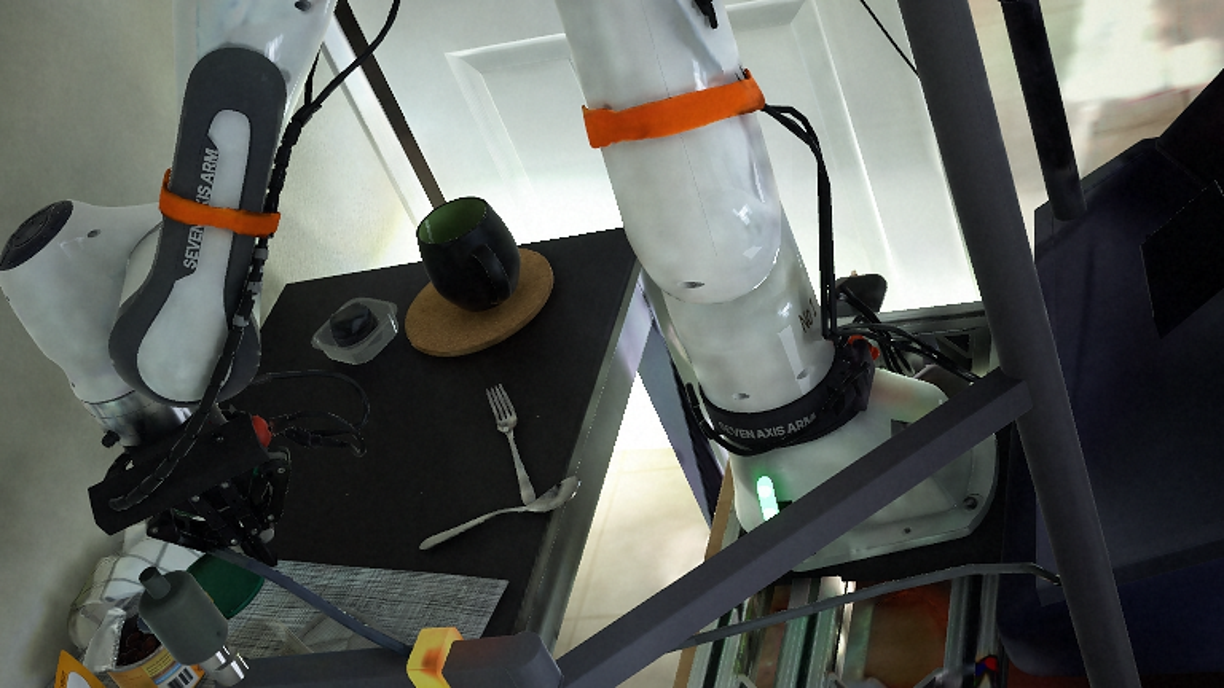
- Compare the depth of the round cork board @ [429, 327] and the silver spoon @ [550, 497]; which is closer to the camera? Answer in a sentence.
- Checking the round cork board @ [429, 327] against the silver spoon @ [550, 497], the one with less depth is the silver spoon.
- Tell me how far it is between the black mug @ [482, 263] and the silver fork @ [525, 491]. I need it in feet. No need to be exact. Answer in a sentence.
- Measured point to point, the black mug @ [482, 263] and the silver fork @ [525, 491] are 1 foot apart.
